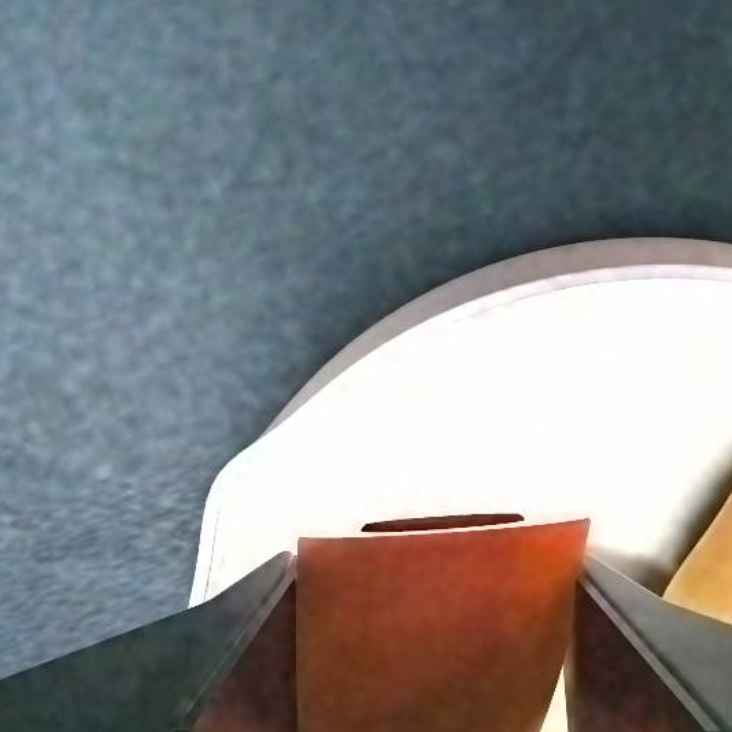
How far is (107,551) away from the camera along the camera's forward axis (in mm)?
241

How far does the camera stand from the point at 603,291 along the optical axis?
8.56 inches

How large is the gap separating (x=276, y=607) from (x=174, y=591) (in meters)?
0.090

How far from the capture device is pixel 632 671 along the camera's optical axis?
139 millimetres

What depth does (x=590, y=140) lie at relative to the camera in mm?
215

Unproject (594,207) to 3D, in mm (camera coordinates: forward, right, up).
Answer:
(219, 30, 21)

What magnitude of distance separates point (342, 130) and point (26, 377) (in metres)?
0.056

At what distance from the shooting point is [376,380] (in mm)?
222

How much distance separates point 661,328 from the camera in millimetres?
222

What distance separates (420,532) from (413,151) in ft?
0.229

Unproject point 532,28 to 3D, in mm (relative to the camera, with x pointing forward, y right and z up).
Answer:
(210, 21, 42)

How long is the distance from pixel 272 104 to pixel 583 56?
40 millimetres

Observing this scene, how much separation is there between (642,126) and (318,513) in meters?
0.068

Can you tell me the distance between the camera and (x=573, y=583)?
169mm

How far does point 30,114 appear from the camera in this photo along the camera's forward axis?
217 millimetres

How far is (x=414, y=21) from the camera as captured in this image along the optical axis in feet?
0.690

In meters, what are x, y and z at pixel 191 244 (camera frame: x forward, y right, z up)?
(0.223, -0.023, 0.016)
